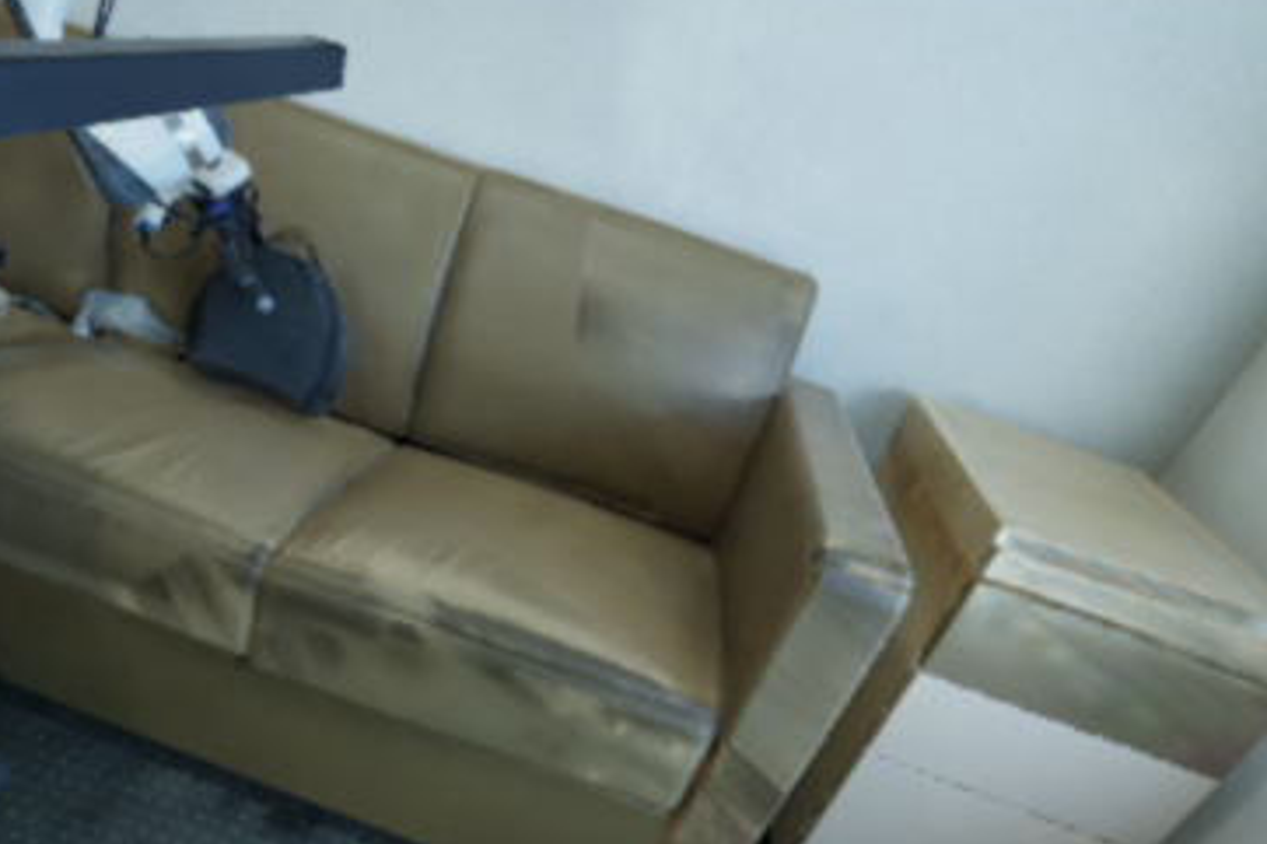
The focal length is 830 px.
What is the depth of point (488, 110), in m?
1.425
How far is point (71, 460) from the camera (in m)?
1.053
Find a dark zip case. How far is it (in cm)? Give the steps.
Pixel: (302, 316)
Opposite edges: (249, 391), (307, 238)
Apparent span = √((307 − 249)² + (391 − 238)²) = 164 px
Real span ≈ 25.3 cm
Depth = focal length × real span / apparent span = 830 × 25.3 / 164 = 128.0 cm
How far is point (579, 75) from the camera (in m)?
1.371
